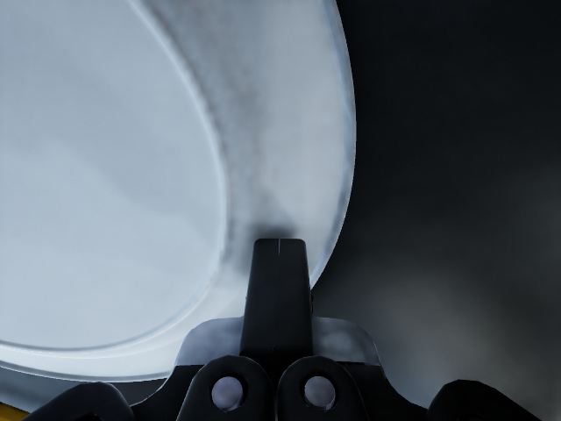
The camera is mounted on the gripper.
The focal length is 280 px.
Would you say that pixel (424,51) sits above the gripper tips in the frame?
Yes.
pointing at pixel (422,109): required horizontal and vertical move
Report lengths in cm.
Right: 3.7 centimeters, up: 4.4 centimeters.
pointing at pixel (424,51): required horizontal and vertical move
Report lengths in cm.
Right: 3.5 centimeters, up: 5.7 centimeters.
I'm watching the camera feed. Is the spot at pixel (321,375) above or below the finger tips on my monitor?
Below.
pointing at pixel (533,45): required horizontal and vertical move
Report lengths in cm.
Right: 6.0 centimeters, up: 5.9 centimeters.
